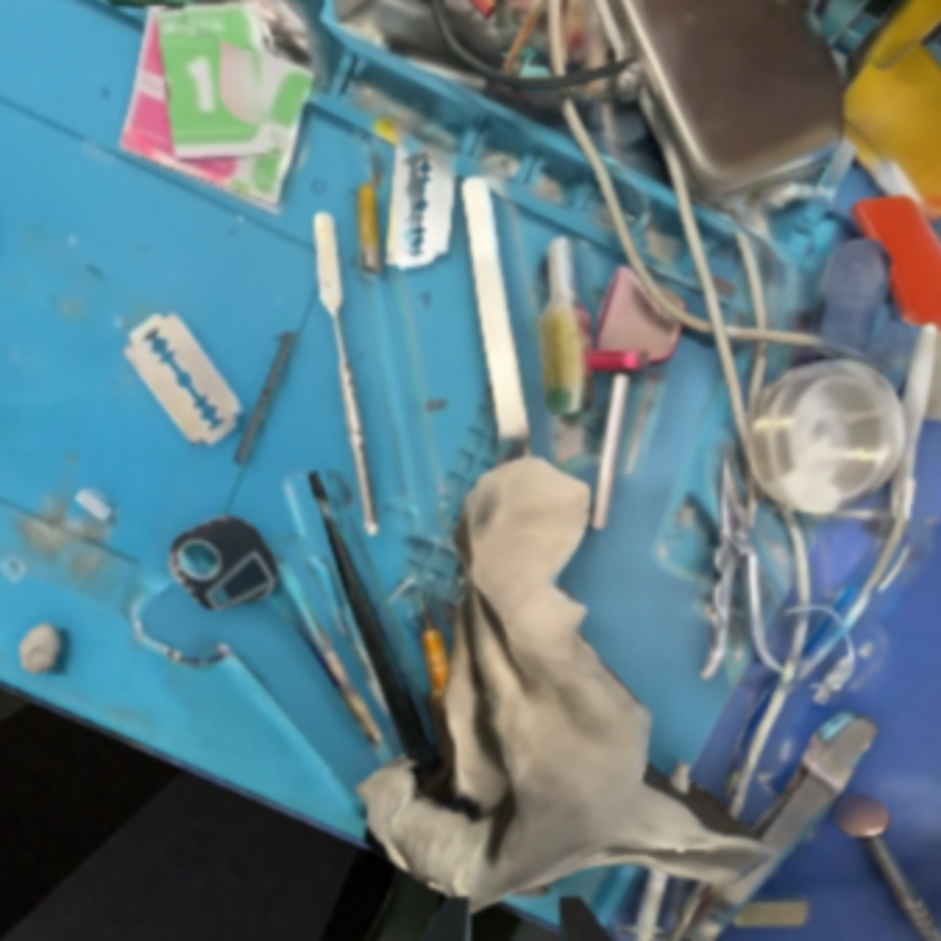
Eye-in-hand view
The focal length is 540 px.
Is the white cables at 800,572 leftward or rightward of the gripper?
Right.
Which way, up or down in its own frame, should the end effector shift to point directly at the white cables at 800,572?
Up.
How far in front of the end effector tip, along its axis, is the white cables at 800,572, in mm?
About 78 mm.
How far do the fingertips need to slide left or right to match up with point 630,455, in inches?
Right: 1.6 in.
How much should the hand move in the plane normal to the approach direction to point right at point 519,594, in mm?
Right: 3 mm; up: 51 mm.
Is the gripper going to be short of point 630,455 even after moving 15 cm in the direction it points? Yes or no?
No.
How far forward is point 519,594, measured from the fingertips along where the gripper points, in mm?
About 52 mm.
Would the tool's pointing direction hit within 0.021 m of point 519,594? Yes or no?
No.
